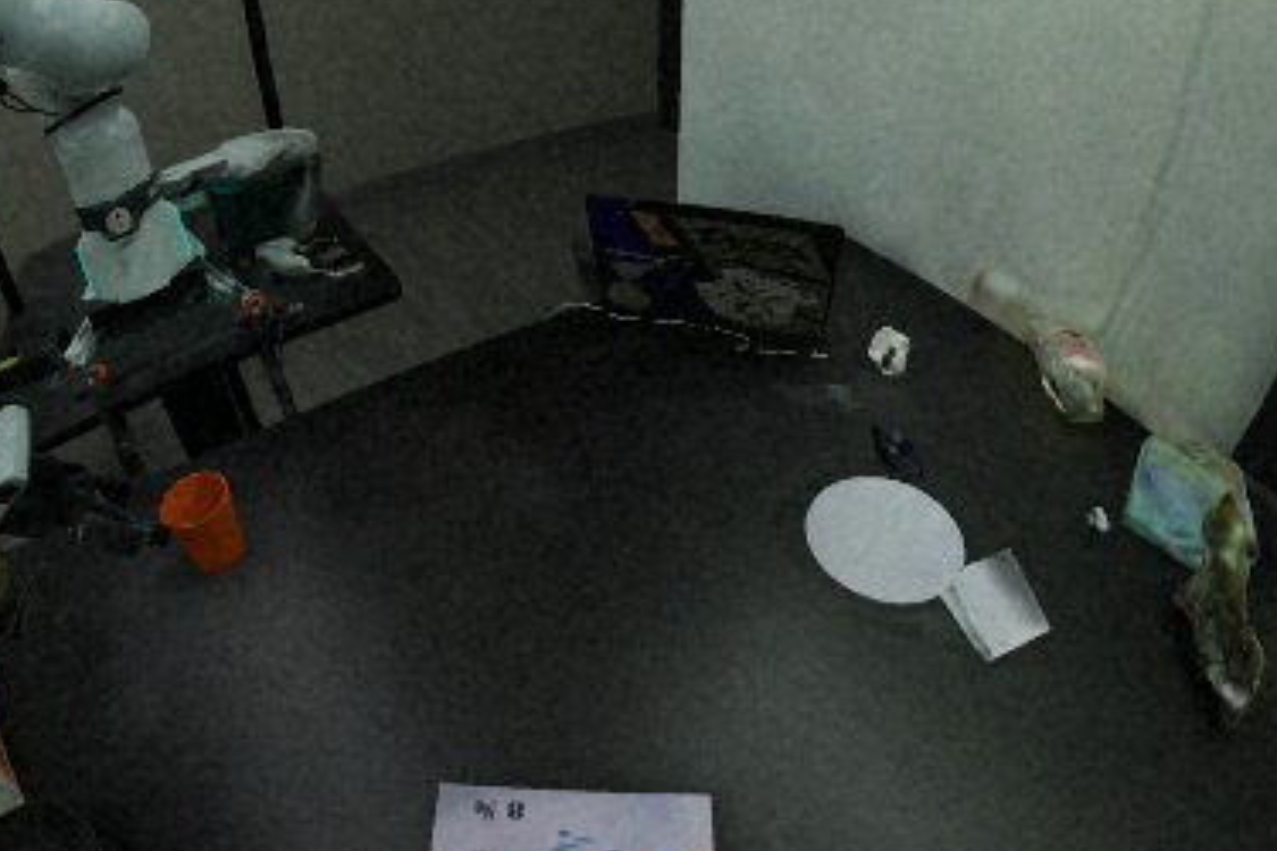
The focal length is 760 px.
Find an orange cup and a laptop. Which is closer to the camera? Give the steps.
Orange cup: pixel (209, 542), depth ≈ 68.3 cm
Laptop: pixel (798, 291), depth ≈ 90.9 cm
Comparison: 68.3 < 90.9
Closer: orange cup
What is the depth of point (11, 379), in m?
0.810
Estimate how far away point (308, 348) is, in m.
2.286
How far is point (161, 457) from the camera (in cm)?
194.8
